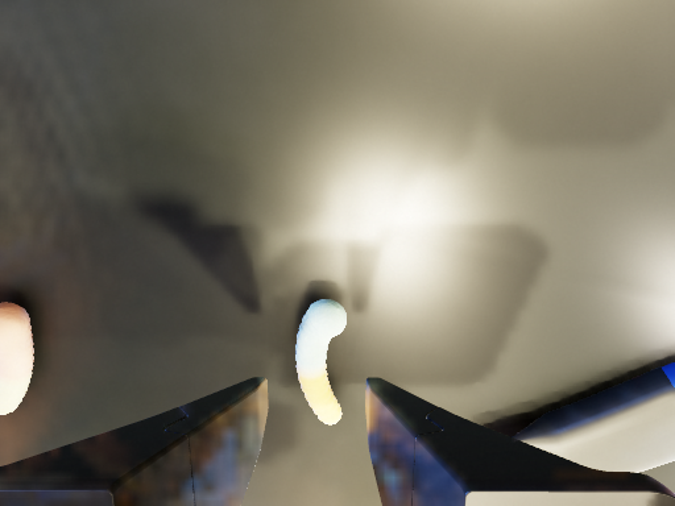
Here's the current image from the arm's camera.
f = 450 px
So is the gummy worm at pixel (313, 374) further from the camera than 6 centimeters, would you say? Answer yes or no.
yes
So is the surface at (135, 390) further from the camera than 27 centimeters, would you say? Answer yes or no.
no
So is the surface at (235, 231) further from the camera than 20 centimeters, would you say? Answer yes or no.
no
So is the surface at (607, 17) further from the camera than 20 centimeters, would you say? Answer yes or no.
no
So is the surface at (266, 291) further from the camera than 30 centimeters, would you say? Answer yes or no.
no
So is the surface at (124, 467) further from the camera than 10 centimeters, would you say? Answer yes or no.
no
